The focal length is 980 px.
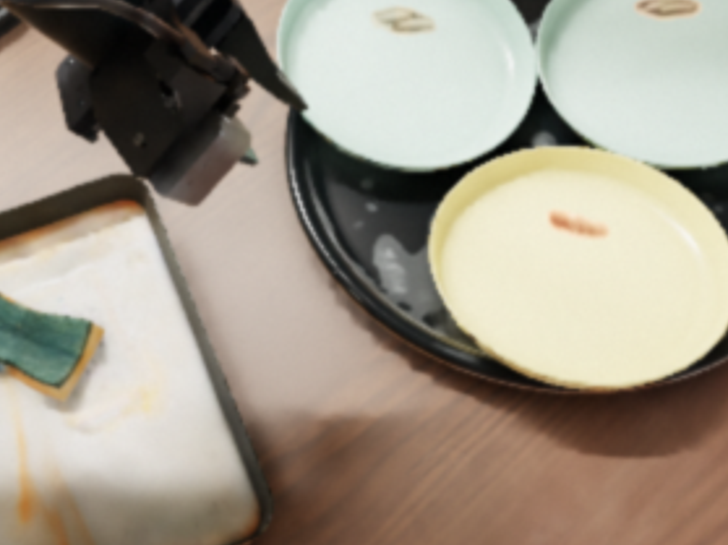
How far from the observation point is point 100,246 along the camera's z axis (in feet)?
2.119

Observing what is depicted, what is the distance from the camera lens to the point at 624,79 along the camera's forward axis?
73.7 cm

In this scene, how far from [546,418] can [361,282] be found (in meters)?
0.141

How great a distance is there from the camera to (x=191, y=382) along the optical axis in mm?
604

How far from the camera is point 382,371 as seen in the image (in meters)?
0.633

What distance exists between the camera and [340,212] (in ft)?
2.237

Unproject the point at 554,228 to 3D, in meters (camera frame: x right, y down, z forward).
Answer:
(0.122, -0.029, 0.677)

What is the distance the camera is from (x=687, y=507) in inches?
23.86

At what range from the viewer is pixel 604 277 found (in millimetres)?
655

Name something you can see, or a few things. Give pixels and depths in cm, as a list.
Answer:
- rectangular tray (147, 470): 57.5 cm
- yellow plate (619, 285): 65.2 cm
- mint green plate (397, 92): 71.6 cm

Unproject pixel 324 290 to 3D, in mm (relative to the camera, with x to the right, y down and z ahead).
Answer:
(-29, 13, 657)

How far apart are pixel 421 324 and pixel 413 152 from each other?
13.2 cm

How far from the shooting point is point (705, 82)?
0.731 m
